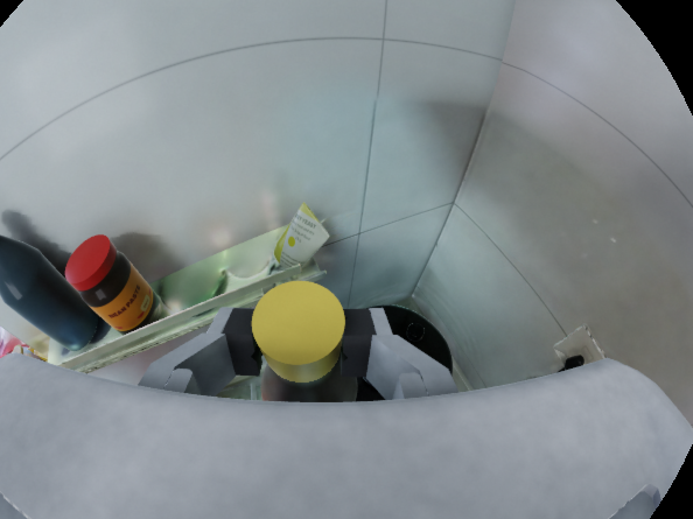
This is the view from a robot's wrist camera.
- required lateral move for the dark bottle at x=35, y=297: left
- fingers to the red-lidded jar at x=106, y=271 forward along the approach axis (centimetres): 10
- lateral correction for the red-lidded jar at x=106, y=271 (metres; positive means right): -0.18
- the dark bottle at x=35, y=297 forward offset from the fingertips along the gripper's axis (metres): 0.07
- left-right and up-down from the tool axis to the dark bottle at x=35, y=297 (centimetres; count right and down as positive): -28, 4
